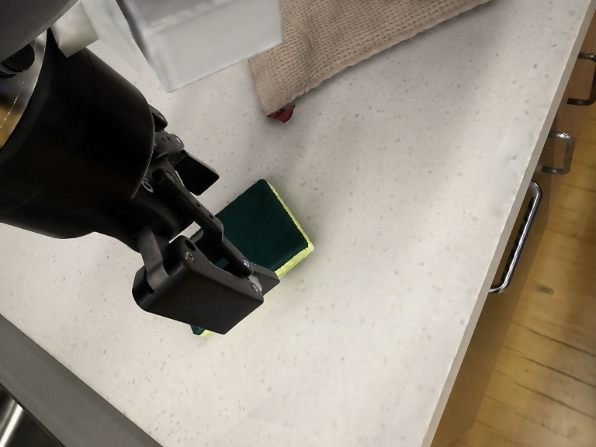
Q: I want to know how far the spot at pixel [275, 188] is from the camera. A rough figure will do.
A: 0.36 m
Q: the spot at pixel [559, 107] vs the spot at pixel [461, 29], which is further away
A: the spot at pixel [559, 107]
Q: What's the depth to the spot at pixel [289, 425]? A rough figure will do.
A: 0.30 m
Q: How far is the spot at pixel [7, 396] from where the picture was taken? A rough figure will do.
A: 0.57 m
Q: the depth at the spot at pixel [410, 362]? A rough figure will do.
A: 0.28 m
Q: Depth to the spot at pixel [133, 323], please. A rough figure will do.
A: 0.39 m
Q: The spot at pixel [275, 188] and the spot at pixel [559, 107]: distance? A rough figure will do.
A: 0.41 m
